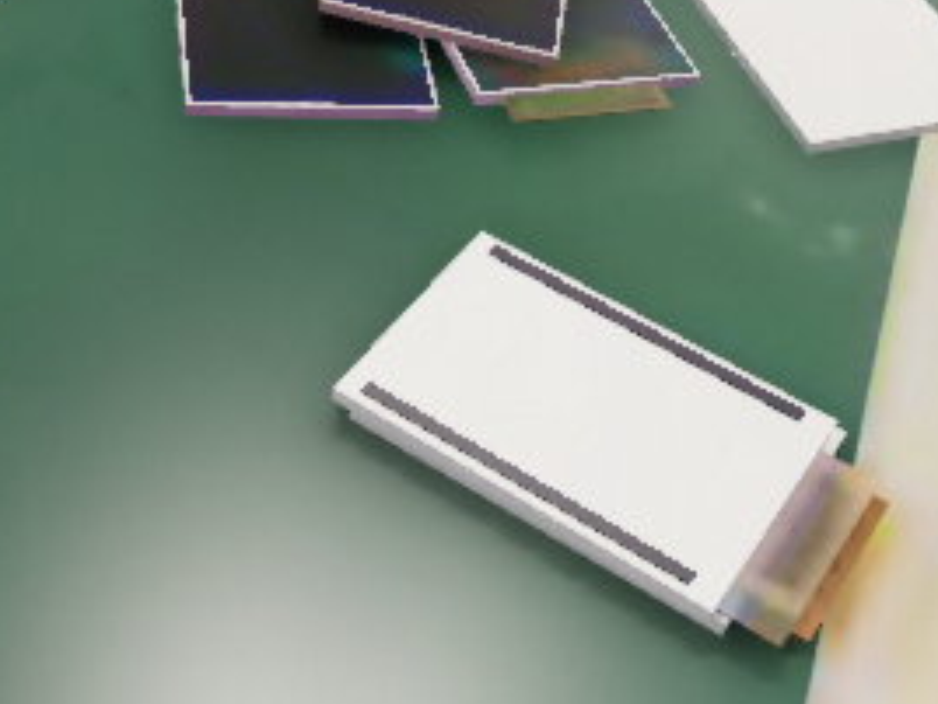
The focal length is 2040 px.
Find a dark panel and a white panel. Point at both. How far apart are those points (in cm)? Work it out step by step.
Dark panel: pixel (624, 57), depth ≈ 37.9 cm
White panel: pixel (652, 436), depth ≈ 30.5 cm
Offset in the image plane ≈ 5.7 cm
Depth offset = 37.9 − 30.5 = 7.4 cm
Straight-line distance = √(offset in the image plane² + depth offset²) = √(5.7² + 7.4²) = 9.3 cm
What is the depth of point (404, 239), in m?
0.34
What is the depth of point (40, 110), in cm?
35.9
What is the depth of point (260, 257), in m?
0.34
